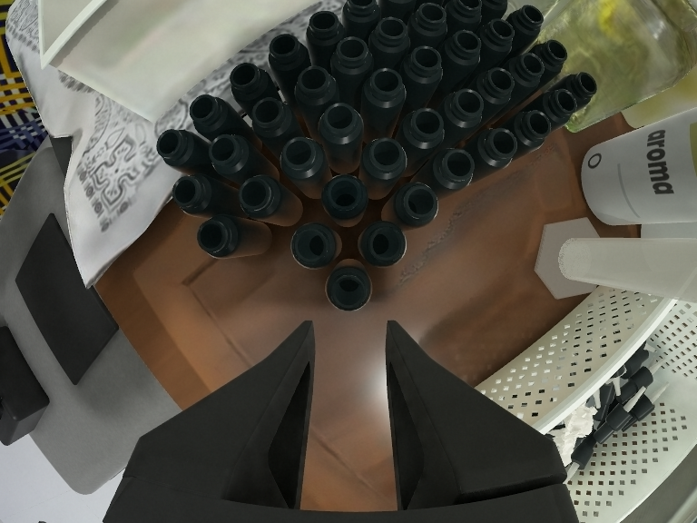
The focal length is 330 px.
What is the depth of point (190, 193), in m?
0.132
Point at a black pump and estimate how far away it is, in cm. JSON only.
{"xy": [630, 387], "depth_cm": 16.2}
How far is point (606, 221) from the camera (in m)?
0.171
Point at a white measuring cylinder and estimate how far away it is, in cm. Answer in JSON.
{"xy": [584, 267], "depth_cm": 15.2}
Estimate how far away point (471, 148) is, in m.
0.130
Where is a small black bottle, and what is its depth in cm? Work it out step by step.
Location: (348, 277)
Edge pixels: (326, 296), (368, 276)
Size in the image = √((368 − 326)² + (296 − 276)²) = 47 px
Real size ≈ 1.8 cm
Depth = focal length × real size ÷ size in the image = 330 × 1.8 ÷ 47 = 12.6 cm
